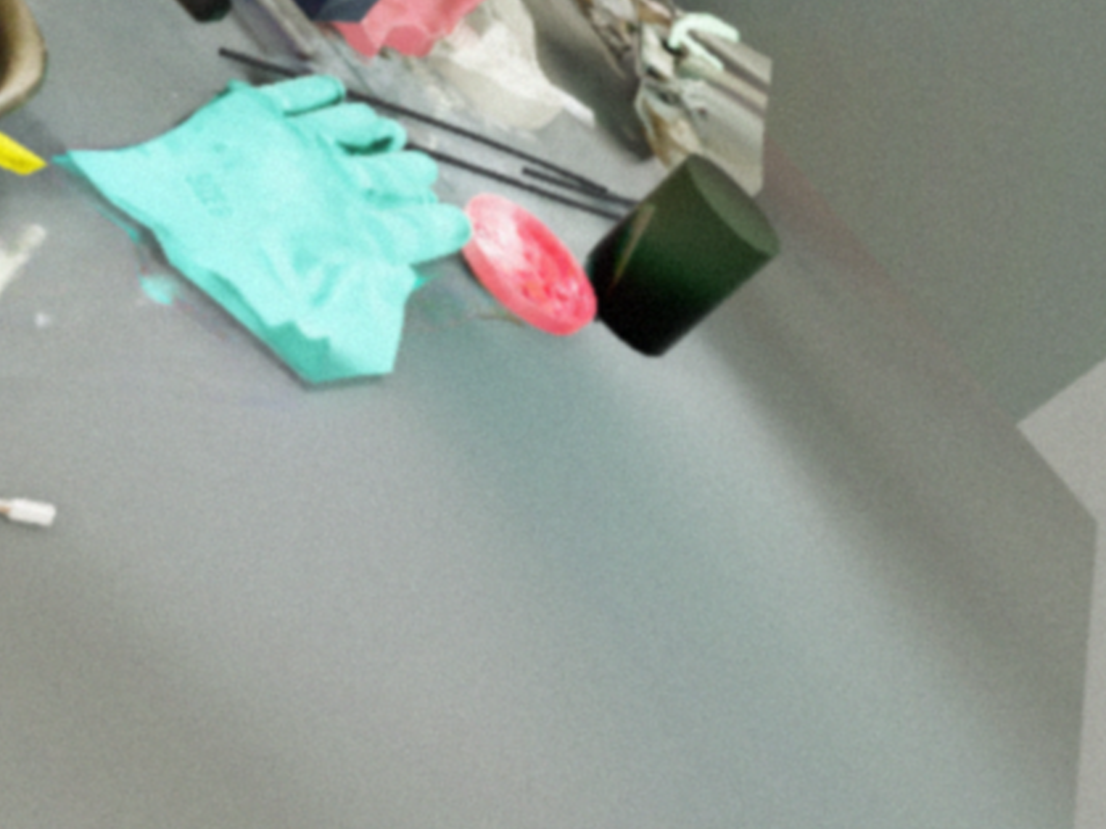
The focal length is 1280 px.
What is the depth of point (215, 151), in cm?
63.5
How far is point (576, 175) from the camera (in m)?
0.99
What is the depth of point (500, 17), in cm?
94.6
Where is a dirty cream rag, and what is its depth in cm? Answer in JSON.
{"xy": [505, 43], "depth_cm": 94.4}
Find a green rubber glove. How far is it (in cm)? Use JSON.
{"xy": [339, 194], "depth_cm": 67.8}
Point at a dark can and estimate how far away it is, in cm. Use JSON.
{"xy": [655, 299], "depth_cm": 84.8}
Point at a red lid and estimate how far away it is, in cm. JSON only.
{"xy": [547, 297], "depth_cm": 81.9}
